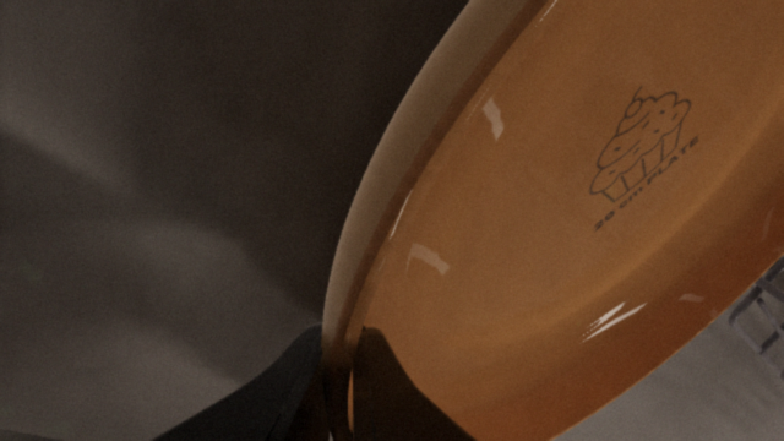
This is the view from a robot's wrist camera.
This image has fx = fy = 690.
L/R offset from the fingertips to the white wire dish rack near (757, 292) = 15.9 centimeters to the right.
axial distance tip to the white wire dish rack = 9.2 centimeters.
